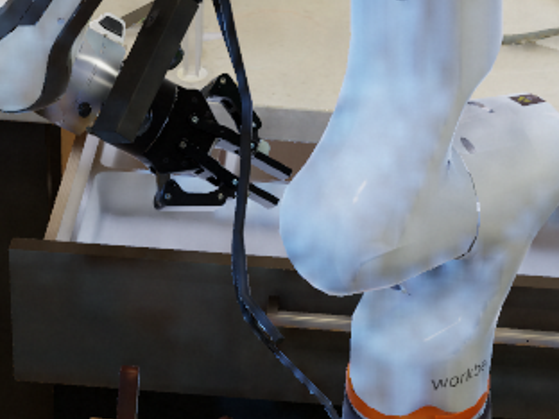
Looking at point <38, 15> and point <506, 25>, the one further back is point <506, 25>.
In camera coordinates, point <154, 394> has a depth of 2.70 m.
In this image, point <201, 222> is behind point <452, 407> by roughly 0.56 m.
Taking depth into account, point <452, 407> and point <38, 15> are 0.45 m apart.
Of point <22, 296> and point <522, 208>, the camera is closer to point <522, 208>.
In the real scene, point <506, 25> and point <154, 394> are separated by 0.52 m, point to point.
